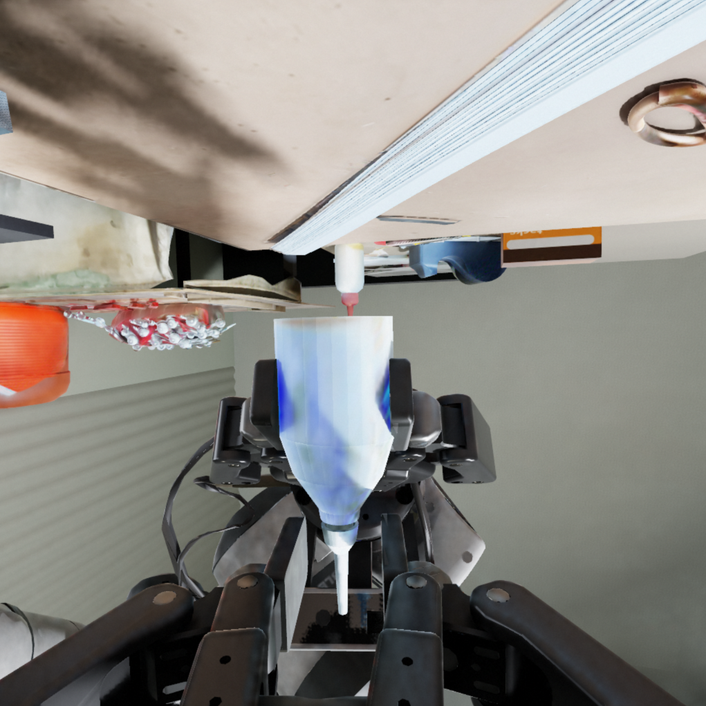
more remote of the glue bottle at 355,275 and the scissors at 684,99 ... The glue bottle
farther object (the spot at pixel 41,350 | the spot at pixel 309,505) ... The spot at pixel 41,350
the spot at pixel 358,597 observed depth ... 0.243m
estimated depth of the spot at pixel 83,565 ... 1.597m
